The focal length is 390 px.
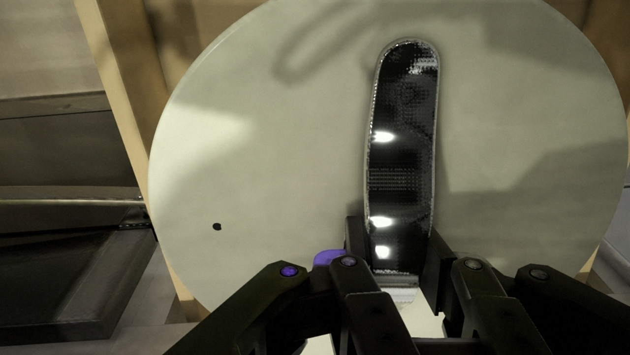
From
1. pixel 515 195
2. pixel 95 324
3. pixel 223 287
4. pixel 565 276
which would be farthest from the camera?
pixel 95 324

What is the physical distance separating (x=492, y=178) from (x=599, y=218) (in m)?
0.057

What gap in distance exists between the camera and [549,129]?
0.147 m

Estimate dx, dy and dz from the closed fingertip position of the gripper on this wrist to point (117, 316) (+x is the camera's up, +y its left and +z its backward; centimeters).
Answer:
(-10.6, 21.7, -20.0)

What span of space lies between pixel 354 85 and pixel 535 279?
0.084m

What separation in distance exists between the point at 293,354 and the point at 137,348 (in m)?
0.287

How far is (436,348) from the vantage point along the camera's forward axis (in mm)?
93

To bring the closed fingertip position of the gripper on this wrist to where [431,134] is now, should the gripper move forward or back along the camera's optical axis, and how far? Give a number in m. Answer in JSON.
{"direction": "back", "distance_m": 0.029}

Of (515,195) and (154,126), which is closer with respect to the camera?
(515,195)

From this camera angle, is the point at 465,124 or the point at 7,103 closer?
the point at 465,124

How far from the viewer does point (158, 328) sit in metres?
0.360

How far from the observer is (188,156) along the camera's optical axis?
6.05 inches

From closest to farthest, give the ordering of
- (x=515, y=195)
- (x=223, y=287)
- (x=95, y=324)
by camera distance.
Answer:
(x=515, y=195) < (x=223, y=287) < (x=95, y=324)

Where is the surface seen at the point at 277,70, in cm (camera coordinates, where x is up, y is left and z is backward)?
(3.7, 1.3, -13.6)

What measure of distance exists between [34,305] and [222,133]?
1.107ft

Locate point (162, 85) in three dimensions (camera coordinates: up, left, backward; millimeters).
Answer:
(77, 128, -329)

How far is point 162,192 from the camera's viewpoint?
0.163 meters

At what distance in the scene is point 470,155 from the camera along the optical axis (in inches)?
5.96

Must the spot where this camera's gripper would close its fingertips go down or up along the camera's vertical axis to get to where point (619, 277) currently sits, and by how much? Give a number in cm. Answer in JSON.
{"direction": "down", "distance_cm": 6.9}

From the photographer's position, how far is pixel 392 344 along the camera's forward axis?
0.083 meters

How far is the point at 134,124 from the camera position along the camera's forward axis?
27.8 centimetres

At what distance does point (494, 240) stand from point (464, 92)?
0.073 m

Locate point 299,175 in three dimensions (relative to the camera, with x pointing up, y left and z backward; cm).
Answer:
(0.1, 0.6, -15.6)

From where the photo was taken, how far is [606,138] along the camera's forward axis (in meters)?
0.150

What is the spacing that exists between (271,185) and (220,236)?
0.037 metres

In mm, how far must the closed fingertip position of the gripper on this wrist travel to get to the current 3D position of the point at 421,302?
51

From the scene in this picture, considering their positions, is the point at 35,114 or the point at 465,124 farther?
the point at 35,114
